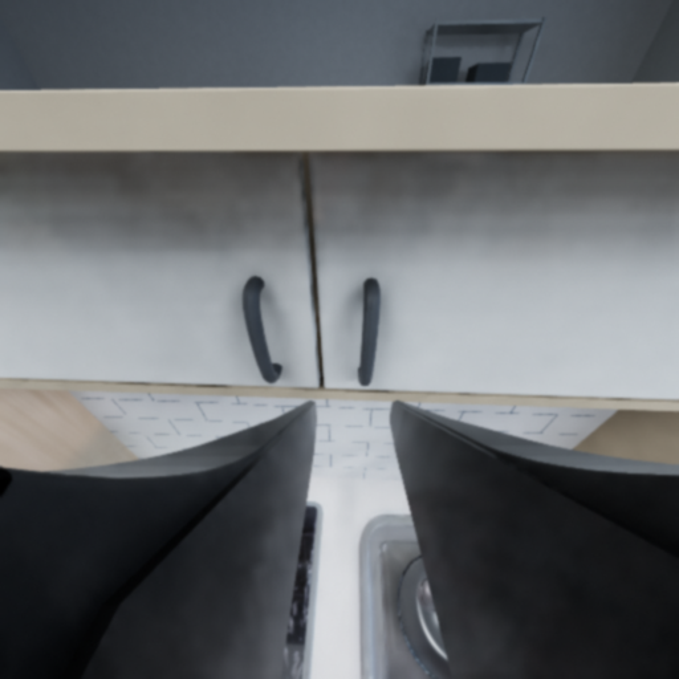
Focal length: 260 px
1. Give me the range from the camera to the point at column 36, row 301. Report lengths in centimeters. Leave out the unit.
13.3
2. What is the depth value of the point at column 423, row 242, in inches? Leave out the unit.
4.1
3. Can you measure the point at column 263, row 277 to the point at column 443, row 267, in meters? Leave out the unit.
0.080
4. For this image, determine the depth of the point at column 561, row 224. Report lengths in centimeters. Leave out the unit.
9.8
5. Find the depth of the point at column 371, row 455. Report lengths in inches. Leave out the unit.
14.0
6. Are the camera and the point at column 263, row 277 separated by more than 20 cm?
no
